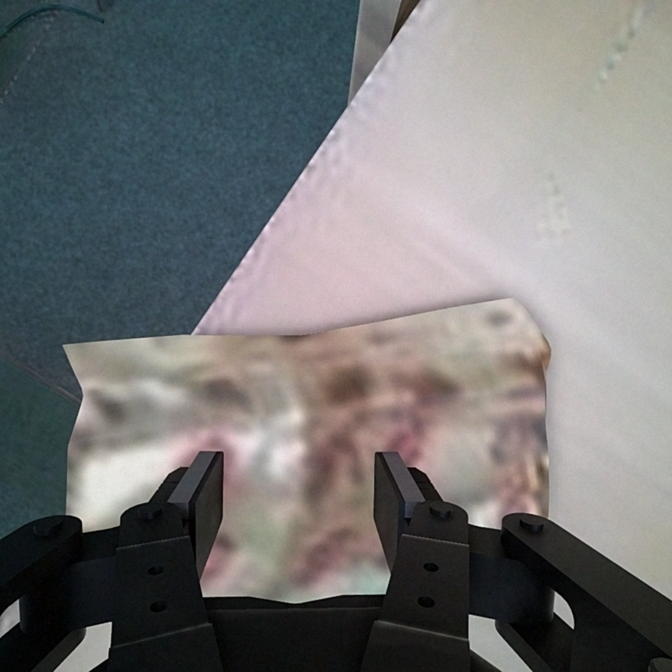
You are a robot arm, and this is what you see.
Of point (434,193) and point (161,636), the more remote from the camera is point (434,193).
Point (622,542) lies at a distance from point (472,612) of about 10.1 centimeters.
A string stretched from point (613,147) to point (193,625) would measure 17.5 centimeters.
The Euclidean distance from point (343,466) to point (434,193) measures 9.2 centimeters.
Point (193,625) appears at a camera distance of 6.5 centimeters.
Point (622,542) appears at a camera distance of 17.4 centimeters.
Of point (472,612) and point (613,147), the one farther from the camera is point (613,147).
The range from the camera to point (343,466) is 15.2 centimeters.
